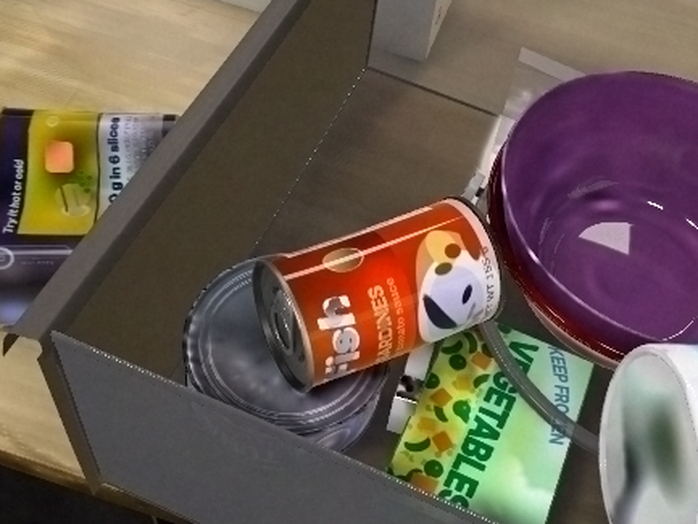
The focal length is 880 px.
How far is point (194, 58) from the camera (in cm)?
50.6
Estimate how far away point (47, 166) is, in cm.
37.6
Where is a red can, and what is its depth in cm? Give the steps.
Position in the image: (434, 258)
Endpoints: (263, 333), (497, 242)
Span in the image = sqrt((497 - 263)^2 + (333 - 242)^2) = 251 px
Physical span ≈ 10.2 cm
Depth = focal length * physical span / span in the image = 880 * 10.2 / 251 = 35.8 cm
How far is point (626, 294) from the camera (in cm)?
43.2
